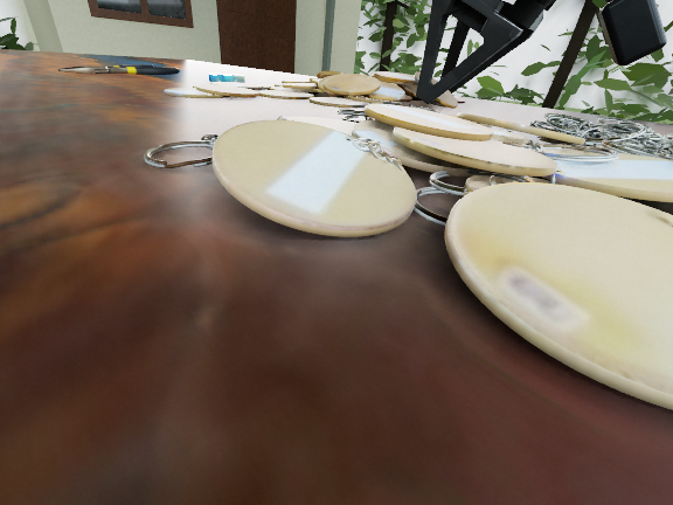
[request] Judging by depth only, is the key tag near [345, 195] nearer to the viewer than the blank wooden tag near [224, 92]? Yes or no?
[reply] Yes
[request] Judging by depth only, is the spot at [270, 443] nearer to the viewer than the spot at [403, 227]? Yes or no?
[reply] Yes
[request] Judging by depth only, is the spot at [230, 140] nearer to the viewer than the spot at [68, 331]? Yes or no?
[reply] No
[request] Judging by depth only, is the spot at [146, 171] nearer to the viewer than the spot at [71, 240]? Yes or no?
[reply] No
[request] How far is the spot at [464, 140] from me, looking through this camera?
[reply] 10.9 cm
